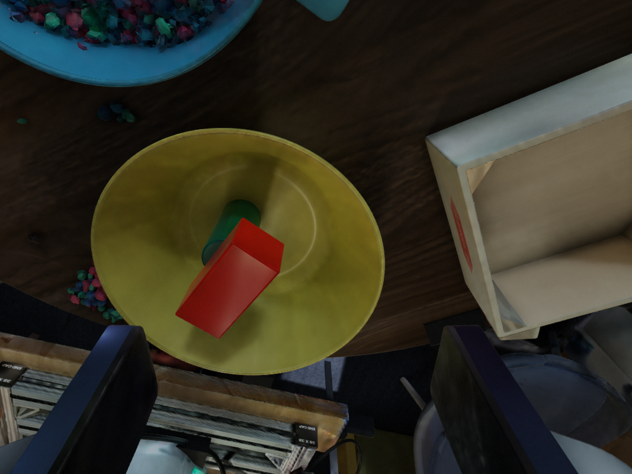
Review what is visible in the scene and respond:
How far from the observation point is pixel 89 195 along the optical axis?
26.6 centimetres

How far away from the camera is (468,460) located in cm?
7.0

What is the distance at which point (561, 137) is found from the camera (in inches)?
9.67

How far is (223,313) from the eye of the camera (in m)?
0.198

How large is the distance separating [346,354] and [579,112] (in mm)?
256

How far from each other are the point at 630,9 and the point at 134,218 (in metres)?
0.316

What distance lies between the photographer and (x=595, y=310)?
0.792ft

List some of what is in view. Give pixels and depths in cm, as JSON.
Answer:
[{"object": "red block", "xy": [228, 289], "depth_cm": 19.0}, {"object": "blue bowl", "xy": [20, 46], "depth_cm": 16.3}]

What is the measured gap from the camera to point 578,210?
27.2 centimetres

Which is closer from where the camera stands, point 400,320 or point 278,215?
point 278,215

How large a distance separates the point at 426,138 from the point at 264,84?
11.1cm

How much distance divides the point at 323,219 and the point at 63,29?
18.4 centimetres

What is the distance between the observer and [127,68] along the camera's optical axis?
174mm

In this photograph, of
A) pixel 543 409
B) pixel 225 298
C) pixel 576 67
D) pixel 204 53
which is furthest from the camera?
pixel 543 409

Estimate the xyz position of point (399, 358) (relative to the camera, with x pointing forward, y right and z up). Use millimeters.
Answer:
(1823, 408, -596)

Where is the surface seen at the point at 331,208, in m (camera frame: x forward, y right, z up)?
(0.256, 0.010, 0.020)

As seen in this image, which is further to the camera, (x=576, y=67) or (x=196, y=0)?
(x=576, y=67)

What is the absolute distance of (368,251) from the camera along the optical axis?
228 millimetres
